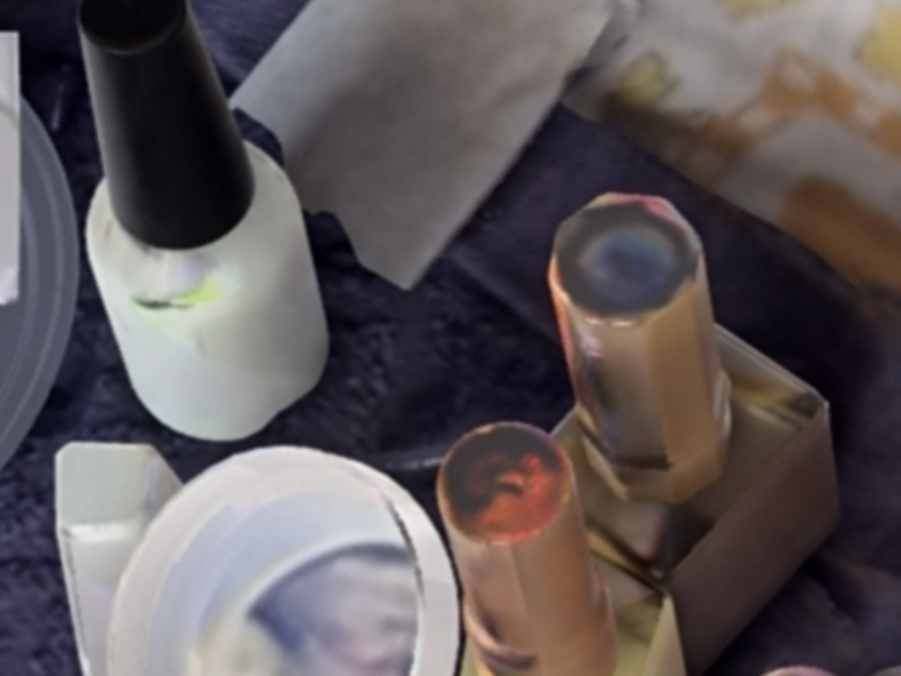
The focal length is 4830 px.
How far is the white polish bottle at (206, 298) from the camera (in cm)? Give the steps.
Actual span ≈ 2.7 cm
Edges: (111, 325), (314, 269)
Span in pixels = √((314 − 111)² + (325 − 269)²) = 211 px
Distance = focal length × actual span / span in pixels = 4830 × 2.7 / 211 = 61.8 cm
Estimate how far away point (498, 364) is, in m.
0.65
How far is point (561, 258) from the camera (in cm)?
55.8
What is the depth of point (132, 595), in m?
0.55
